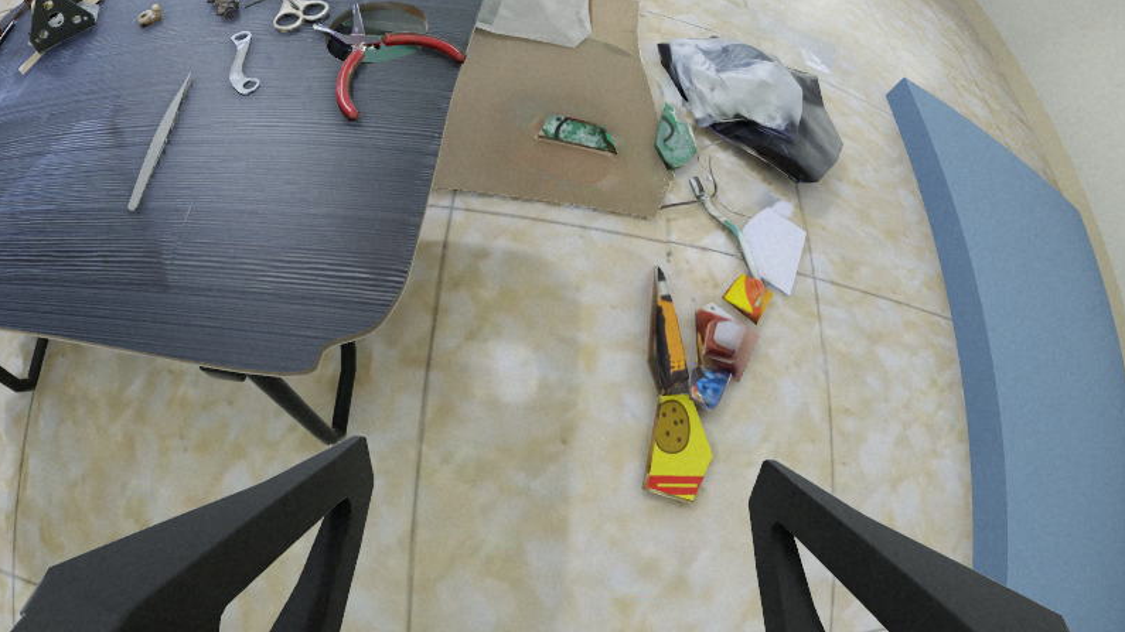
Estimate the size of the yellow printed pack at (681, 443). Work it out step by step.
Real size ≈ 10.8 cm
Opposite edges: (672, 498), (689, 400)
Size in the image = √((689 − 672)² + (498 − 400)²) = 99 px
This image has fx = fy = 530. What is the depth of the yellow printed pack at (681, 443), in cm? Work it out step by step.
Depth = focal length × real size ÷ size in the image = 530 × 10.8 ÷ 99 = 57.8 cm
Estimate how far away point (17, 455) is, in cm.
36.9
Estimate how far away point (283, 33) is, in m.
0.285
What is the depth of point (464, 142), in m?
0.581
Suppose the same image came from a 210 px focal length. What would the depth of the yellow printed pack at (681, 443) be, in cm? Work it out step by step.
Depth = focal length × real size ÷ size in the image = 210 × 10.8 ÷ 99 = 22.9 cm
